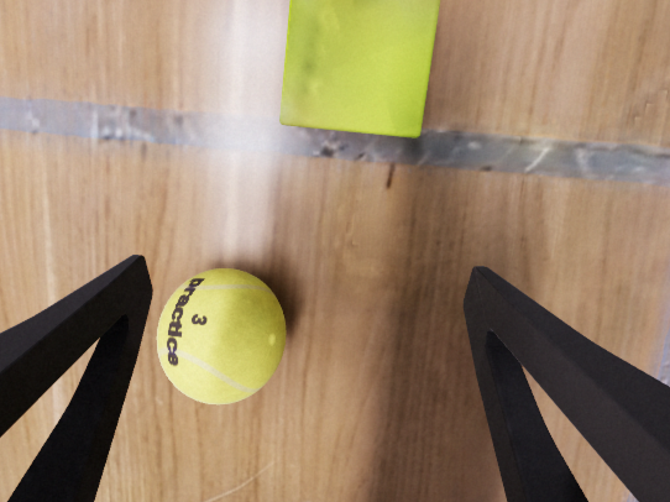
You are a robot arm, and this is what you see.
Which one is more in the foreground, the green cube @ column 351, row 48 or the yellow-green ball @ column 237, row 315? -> Looking at the green cube @ column 351, row 48 and the yellow-green ball @ column 237, row 315, the camera sits closer to the green cube.
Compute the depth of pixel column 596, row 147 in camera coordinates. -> The camera's distance to pixel column 596, row 147 comes out to 227 mm.
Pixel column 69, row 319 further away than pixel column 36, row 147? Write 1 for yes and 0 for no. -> 0
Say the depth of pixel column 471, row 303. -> The camera sees pixel column 471, row 303 at a depth of 114 mm.
